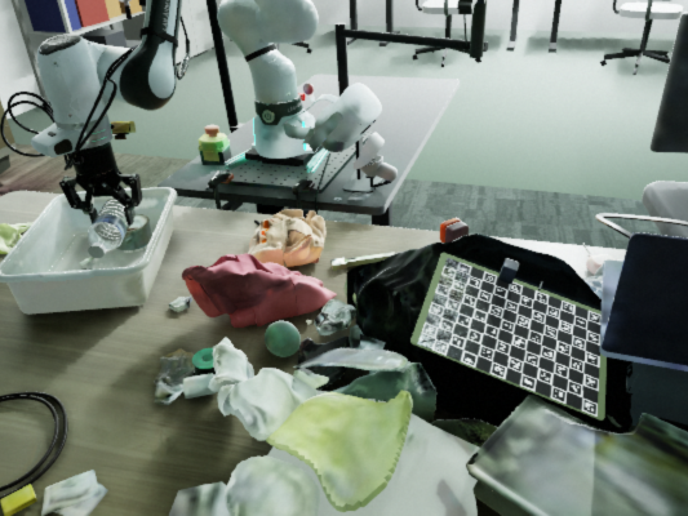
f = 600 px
How big is the depth gap between the plastic water bottle at pixel (111, 227) and the yellow cloth at pixel (325, 431) in meters? 0.380
camera to the calibration board at pixel (567, 339) distance pls
Measure in meters. 0.835
what depth is the white cloth at pixel (236, 377) at
Measure in meters. 0.844
What's the depth to the pink cloth at pixel (226, 279) in meters? 1.032
Let me check the distance from the white cloth at pixel (236, 377) to the yellow cloth at pixel (325, 431). Measure in meters. 0.162
Camera-wise, the point at (106, 320) or the point at (138, 239), which is closer? point at (106, 320)
Which object has the greater depth, the point at (156, 29) or the point at (378, 80)? point at (378, 80)
